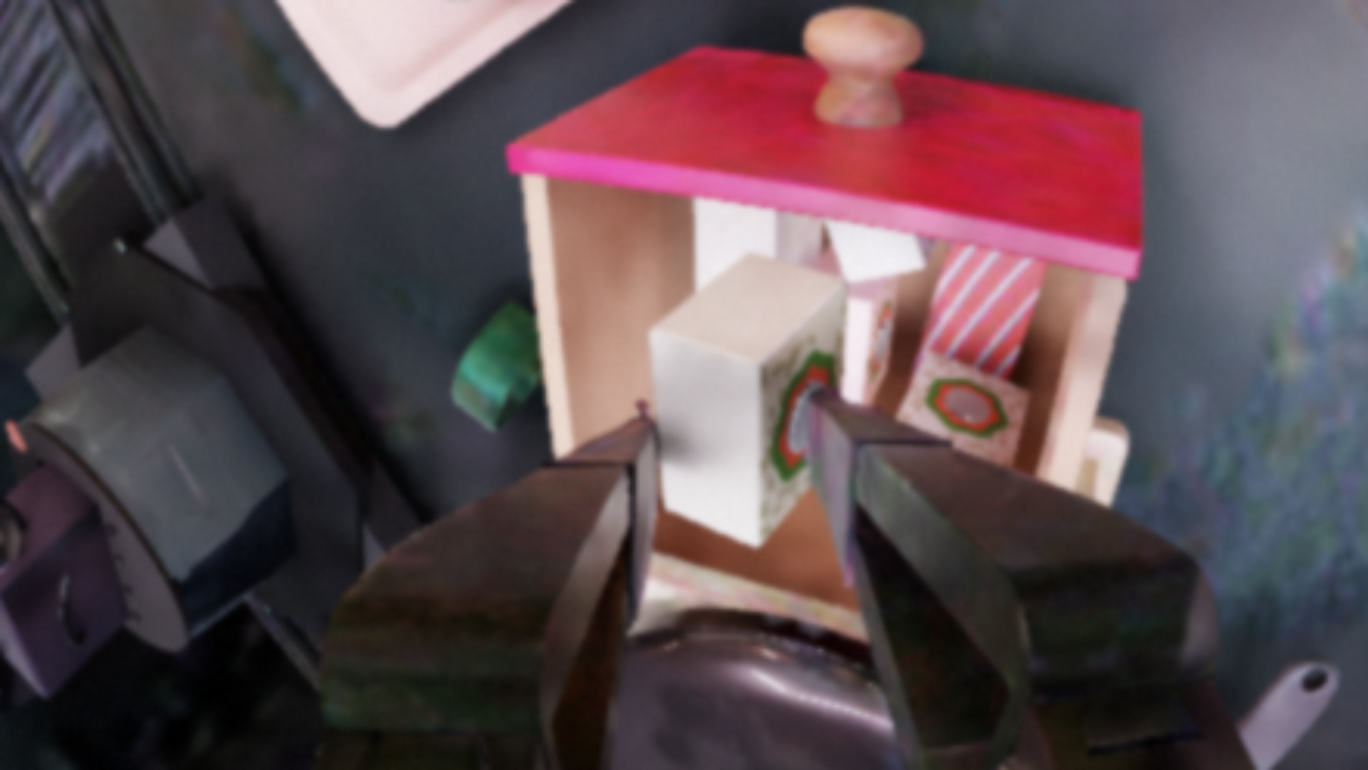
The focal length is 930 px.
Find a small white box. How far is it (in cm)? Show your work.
Pixel: (715, 476)
Endpoints: (690, 518), (781, 261)
Span in pixels = sqrt((781 - 690)^2 + (518 - 261)^2) = 273 px
Real span ≈ 4.5 cm
Depth = focal length * real span / span in pixels = 930 * 4.5 / 273 = 15.3 cm
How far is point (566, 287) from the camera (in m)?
0.189
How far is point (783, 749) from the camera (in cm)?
19.1
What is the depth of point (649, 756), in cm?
21.4
